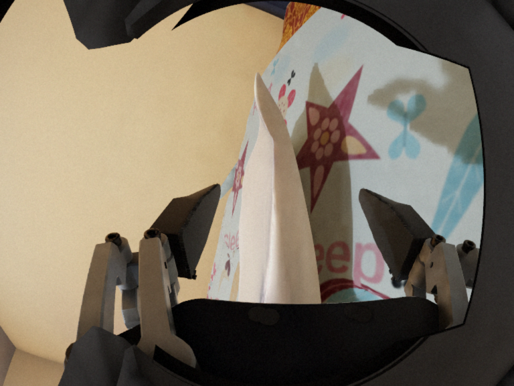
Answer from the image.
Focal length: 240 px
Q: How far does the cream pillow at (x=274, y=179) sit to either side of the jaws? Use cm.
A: Left 0.8 cm
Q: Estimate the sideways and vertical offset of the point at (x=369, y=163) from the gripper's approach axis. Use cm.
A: Right 11.3 cm, then down 3.0 cm
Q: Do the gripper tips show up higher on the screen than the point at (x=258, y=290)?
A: Yes
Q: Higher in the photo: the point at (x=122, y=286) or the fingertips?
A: The fingertips
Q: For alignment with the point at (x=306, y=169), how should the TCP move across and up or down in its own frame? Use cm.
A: Right 5.1 cm, then down 8.6 cm
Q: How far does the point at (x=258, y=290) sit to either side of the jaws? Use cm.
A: Left 2.0 cm
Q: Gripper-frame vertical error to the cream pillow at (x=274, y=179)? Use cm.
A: Down 2.9 cm
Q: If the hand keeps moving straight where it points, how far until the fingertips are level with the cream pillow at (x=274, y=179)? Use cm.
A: 8.5 cm
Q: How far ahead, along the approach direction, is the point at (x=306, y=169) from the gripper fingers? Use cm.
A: 28.6 cm
